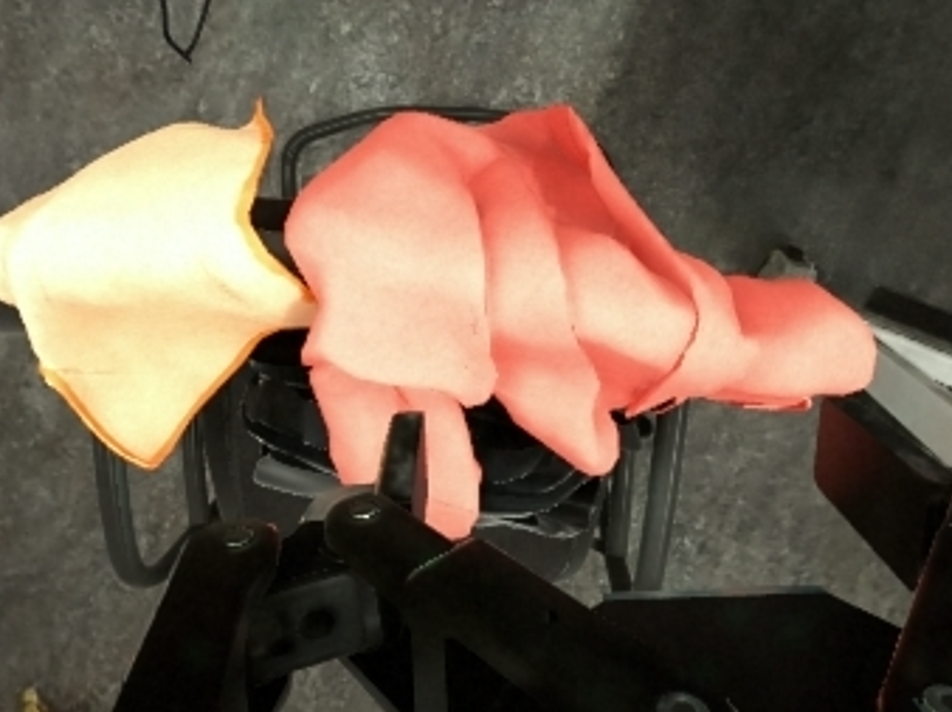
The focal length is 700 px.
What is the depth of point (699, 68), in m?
1.19
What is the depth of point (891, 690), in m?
0.07
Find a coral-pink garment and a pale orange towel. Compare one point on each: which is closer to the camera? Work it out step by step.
Coral-pink garment: at (570, 291), depth ≈ 31.8 cm
Pale orange towel: at (142, 322), depth ≈ 38.9 cm
Compare the depths: 31.8 < 38.9
Closer to the camera: coral-pink garment
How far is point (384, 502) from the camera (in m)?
0.11
